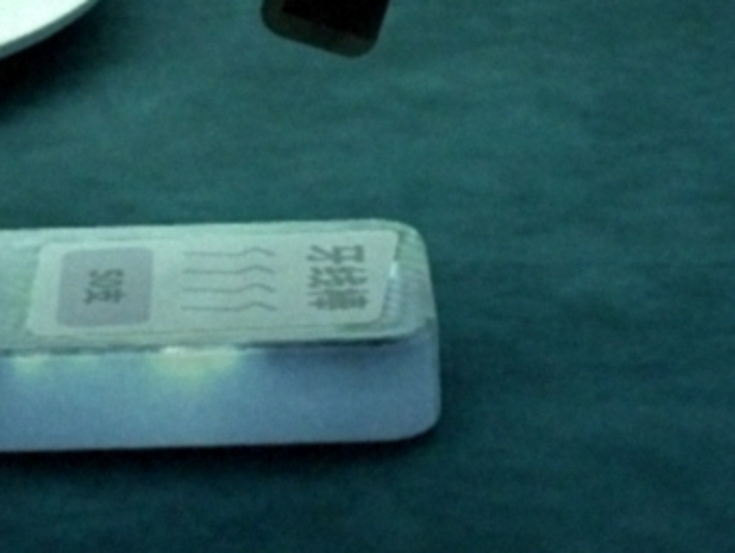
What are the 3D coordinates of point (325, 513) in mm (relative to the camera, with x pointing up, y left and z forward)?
(-45, 8, 734)

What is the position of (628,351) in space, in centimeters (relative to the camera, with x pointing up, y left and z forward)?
(-1.5, -5.4, 79.5)

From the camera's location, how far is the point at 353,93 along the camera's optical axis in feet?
3.062

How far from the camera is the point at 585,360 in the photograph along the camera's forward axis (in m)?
0.792

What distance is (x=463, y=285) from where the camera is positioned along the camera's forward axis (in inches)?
32.61

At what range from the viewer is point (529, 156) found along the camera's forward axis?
0.893m

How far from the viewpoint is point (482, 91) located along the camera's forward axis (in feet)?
3.056

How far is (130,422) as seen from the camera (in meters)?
0.755

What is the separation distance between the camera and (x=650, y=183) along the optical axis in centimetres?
87.5

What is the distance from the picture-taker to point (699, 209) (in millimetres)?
861

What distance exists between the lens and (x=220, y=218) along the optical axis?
0.866 m

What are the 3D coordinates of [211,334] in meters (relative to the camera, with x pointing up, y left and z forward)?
(-0.011, 0.031, 0.753)
